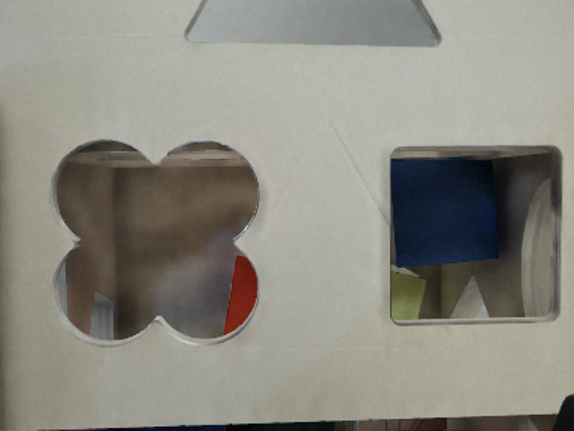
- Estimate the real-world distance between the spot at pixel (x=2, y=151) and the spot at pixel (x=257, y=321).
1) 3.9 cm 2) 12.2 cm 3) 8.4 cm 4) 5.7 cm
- 4
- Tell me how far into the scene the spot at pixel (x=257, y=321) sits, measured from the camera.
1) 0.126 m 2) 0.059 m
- 1
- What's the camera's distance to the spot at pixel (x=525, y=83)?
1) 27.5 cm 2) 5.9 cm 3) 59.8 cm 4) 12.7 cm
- 4
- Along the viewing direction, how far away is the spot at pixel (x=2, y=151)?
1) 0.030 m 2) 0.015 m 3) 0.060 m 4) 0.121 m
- 4
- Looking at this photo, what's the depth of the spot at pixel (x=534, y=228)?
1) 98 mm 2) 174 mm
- 2
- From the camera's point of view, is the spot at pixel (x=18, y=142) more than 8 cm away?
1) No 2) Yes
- 2
